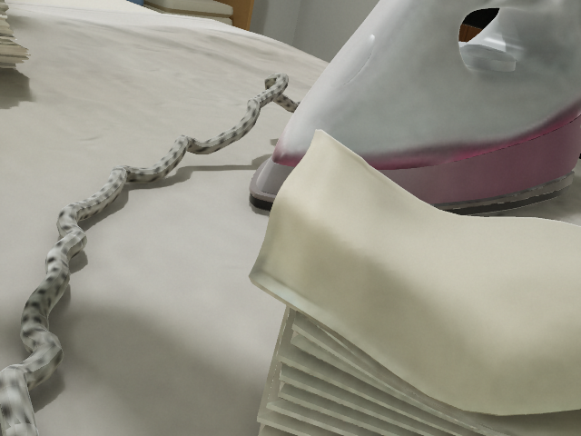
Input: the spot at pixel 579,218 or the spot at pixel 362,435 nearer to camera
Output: The spot at pixel 362,435
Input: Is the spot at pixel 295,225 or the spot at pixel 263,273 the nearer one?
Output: The spot at pixel 263,273
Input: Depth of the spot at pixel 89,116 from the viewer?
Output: 0.367 meters
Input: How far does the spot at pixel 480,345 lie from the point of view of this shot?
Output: 0.167 meters
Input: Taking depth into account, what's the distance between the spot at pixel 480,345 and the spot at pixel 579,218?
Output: 0.234 meters
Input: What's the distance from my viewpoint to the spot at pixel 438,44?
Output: 0.323 meters
